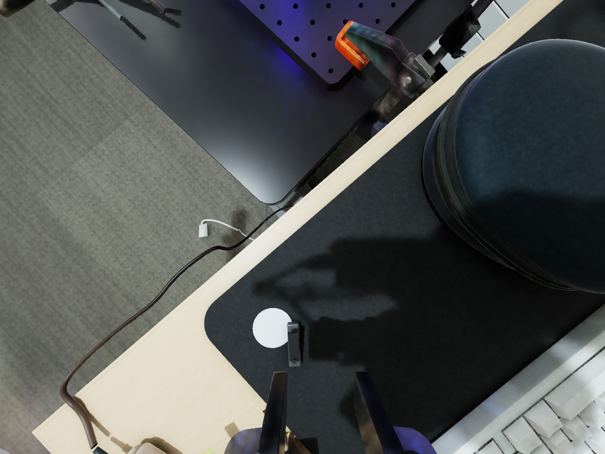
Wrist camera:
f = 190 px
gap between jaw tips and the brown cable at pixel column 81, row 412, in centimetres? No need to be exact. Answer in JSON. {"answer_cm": 24}
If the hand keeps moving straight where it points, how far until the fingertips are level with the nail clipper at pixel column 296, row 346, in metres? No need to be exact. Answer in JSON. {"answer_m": 0.07}
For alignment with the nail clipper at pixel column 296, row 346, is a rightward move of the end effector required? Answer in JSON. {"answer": false}
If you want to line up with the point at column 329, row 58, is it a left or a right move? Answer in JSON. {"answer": "right"}
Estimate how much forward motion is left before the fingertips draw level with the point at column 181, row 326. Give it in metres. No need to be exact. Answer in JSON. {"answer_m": 0.08}
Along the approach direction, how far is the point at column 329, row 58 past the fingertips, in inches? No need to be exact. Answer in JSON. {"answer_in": 4}
